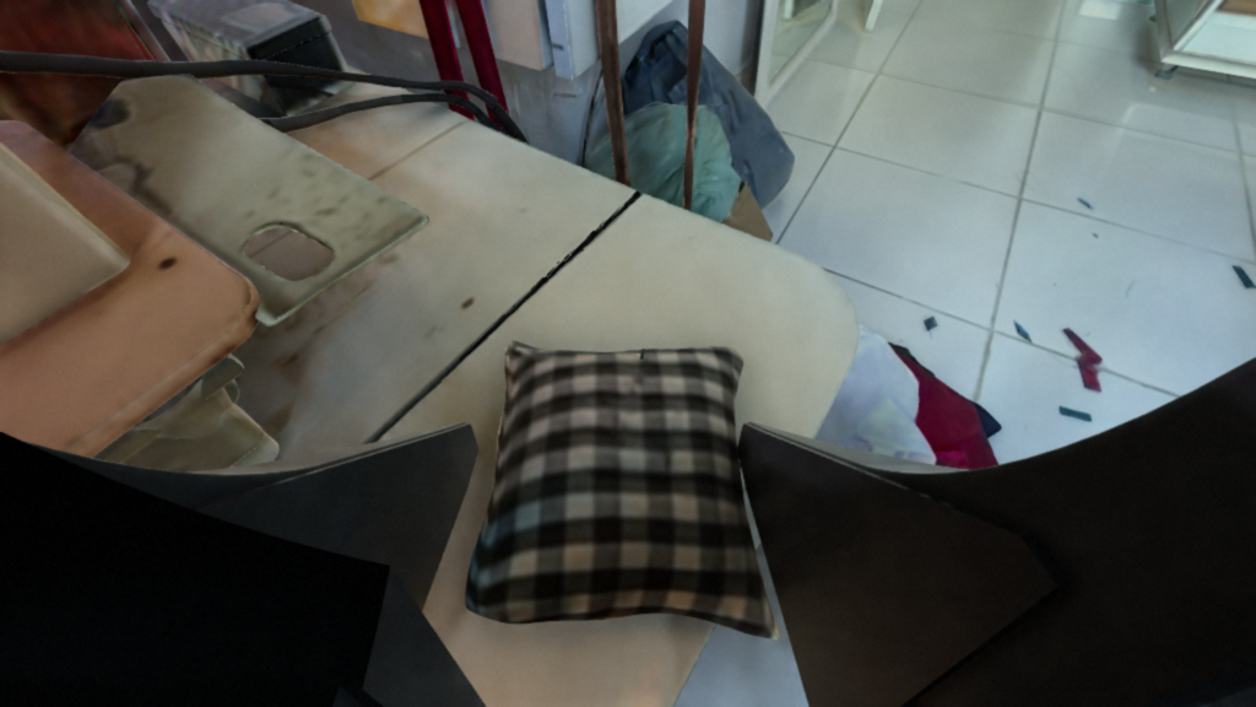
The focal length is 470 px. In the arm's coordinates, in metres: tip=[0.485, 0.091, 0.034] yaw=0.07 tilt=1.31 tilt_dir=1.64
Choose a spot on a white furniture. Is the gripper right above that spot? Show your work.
White furniture: at (569, 36)
Where the gripper would land: (613, 473)
Error right in the picture ≈ -0.031 m
Error up in the picture ≈ 0.288 m
Picture right, in the arm's axes = (cos(yaw), sin(yaw)) = (cos(0.07), sin(0.07)) = (0.998, 0.070)
Picture up, in the arm's axes = (-sin(yaw), cos(yaw)) = (-0.070, 0.998)
Move = error right * picture right + error up * picture up = -0.031 * (0.998, 0.070) + 0.288 * (-0.070, 0.998) = (-0.051, 0.285) m
Goal = tip + move = (0.485, 0.091) + (-0.051, 0.285) = (0.434, 0.376) m
Length of the move = sqrt((-0.051)^2 + 0.285^2) = 0.290 m
Lined up (within 0.02 m)? 0.290 >= 0.02, so no
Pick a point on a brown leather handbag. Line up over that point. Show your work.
Brown leather handbag: at (616, 109)
Where the gripper would land: (613, 473)
Error right in the picture ≈ -0.005 m
Error up in the picture ≈ 0.318 m
Picture right, in the arm's axes = (cos(yaw), sin(yaw)) = (cos(0.07), sin(0.07)) = (0.998, 0.070)
Picture up, in the arm's axes = (-sin(yaw), cos(yaw)) = (-0.070, 0.998)
Move = error right * picture right + error up * picture up = -0.005 * (0.998, 0.070) + 0.318 * (-0.070, 0.998) = (-0.027, 0.317) m
Goal = tip + move = (0.485, 0.091) + (-0.027, 0.317) = (0.458, 0.408) m
Length of the move = sqrt((-0.027)^2 + 0.317^2) = 0.318 m
Lined up before the move (within 0.02 m)? 0.318 >= 0.02, so no
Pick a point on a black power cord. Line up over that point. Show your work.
Black power cord: at (326, 114)
Where the gripper would land: (613, 473)
Error right in the picture ≈ -0.163 m
Error up in the picture ≈ 0.206 m
Picture right, in the arm's axes = (cos(yaw), sin(yaw)) = (cos(0.07), sin(0.07)) = (0.998, 0.070)
Picture up, in the arm's axes = (-sin(yaw), cos(yaw)) = (-0.070, 0.998)
Move = error right * picture right + error up * picture up = -0.163 * (0.998, 0.070) + 0.206 * (-0.070, 0.998) = (-0.177, 0.194) m
Goal = tip + move = (0.485, 0.091) + (-0.177, 0.194) = (0.308, 0.285) m
Length of the move = sqrt((-0.177)^2 + 0.194^2) = 0.263 m
Lined up before the move (within 0.02 m)? 0.263 >= 0.02, so no
